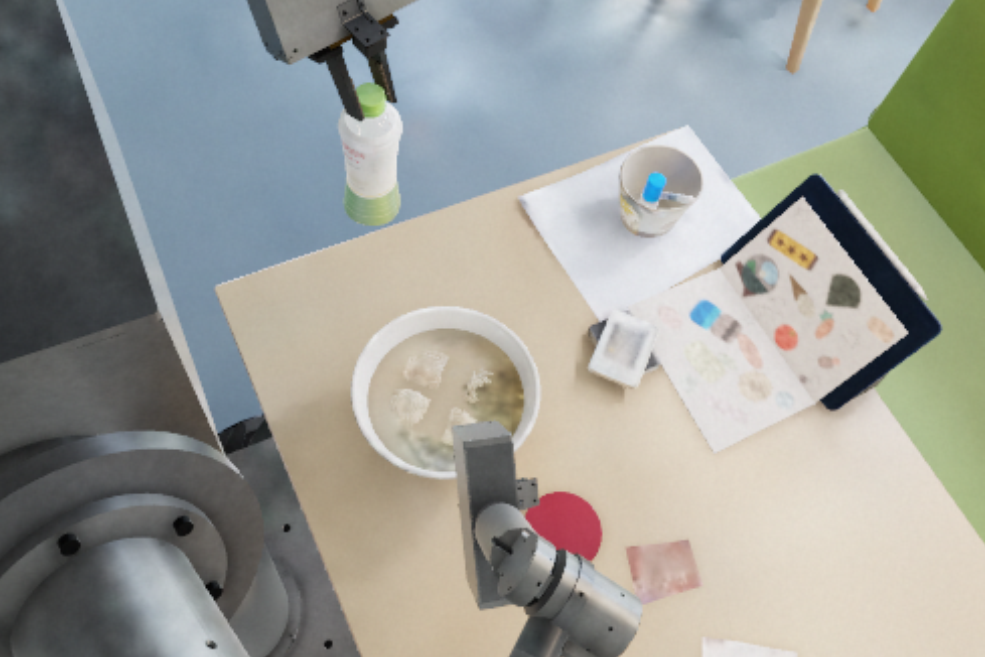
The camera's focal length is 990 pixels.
Side to side, the width of the open booklet @ (762,353) is about 0.27 meters.
The width across the whitish-grey rounded rectangular slab @ (625,345) works out to 0.06 meters.
Along the camera's viewing axis, the open booklet @ (762,353) is 1.28 meters out.
The scene depth at the whitish-grey rounded rectangular slab @ (625,345) is 1.24 meters.
The open booklet @ (762,353) and the white bowl @ (383,353) sit about 0.49 meters from each other.
The white bowl @ (383,353) has a depth from the camera of 1.13 meters.
